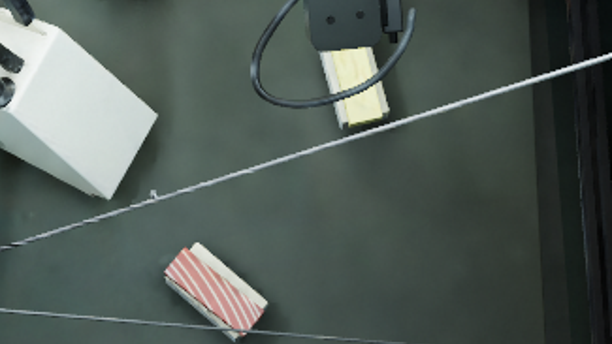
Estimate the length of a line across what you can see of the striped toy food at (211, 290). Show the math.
Physical size ~ 7.7 cm
Edges: (173, 259), (255, 325)
Size in pixels = sqrt((255 - 173)**2 + (325 - 259)**2) = 105 px
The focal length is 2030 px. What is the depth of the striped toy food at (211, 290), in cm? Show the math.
Depth = focal length * physical size / size in pixels = 2030 * 7.7 / 105 = 148.9 cm
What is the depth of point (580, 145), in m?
1.521
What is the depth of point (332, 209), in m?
1.536
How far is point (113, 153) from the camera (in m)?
1.512
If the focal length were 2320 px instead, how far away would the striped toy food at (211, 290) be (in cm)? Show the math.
Depth = focal length * physical size / size in pixels = 2320 * 7.7 / 105 = 170.1 cm
